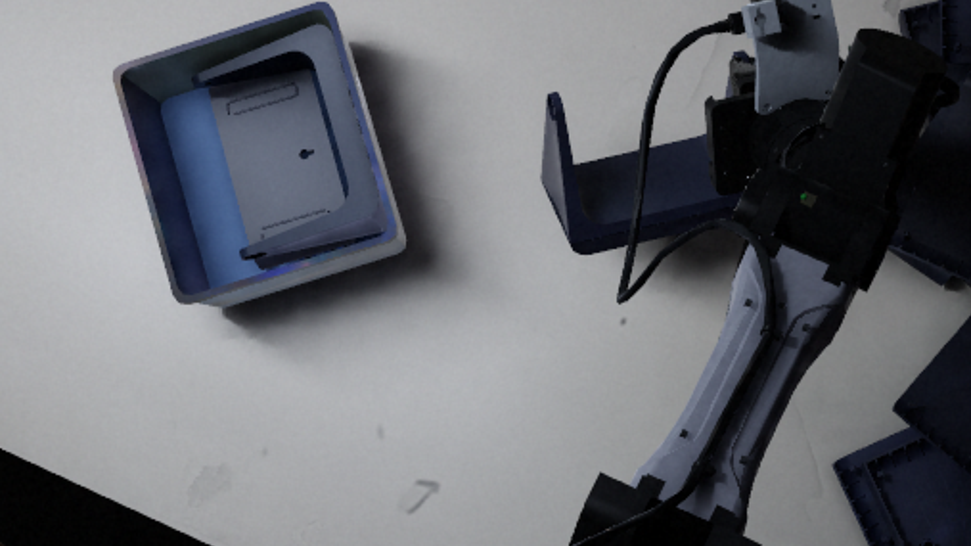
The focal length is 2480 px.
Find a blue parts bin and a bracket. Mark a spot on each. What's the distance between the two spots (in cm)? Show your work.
Blue parts bin: at (192, 165), depth ≈ 175.3 cm
Bracket: at (571, 186), depth ≈ 160.2 cm
Offset across the image ≈ 27.2 cm
Depth offset = 175.3 − 160.2 = 15.1 cm
Total distance = √(offset across the image² + depth offset²) = √(27.2² + 15.1²) = 31.1 cm
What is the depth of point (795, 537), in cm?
169.3
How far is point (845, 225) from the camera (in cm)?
137.5
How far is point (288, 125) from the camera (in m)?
1.741
